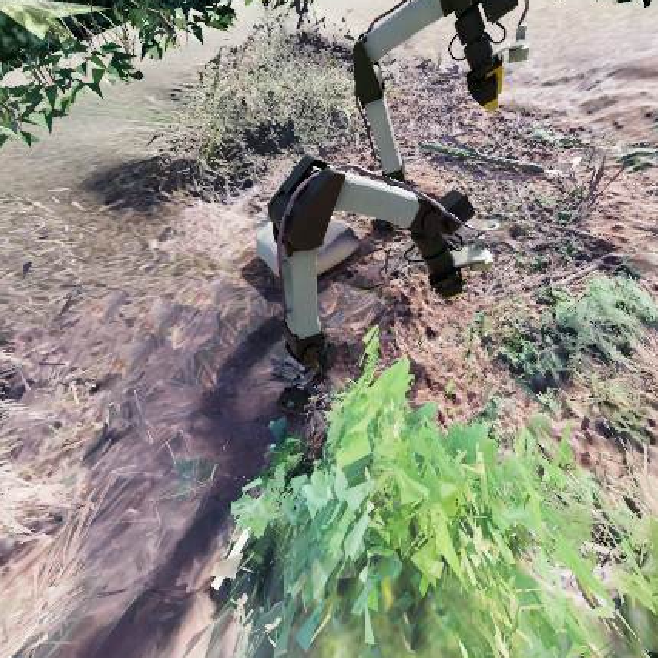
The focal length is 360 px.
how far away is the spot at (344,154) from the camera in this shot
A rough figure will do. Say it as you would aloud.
one hundred seventy centimetres
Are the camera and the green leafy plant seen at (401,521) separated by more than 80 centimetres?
nope
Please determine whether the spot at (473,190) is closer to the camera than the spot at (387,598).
nope
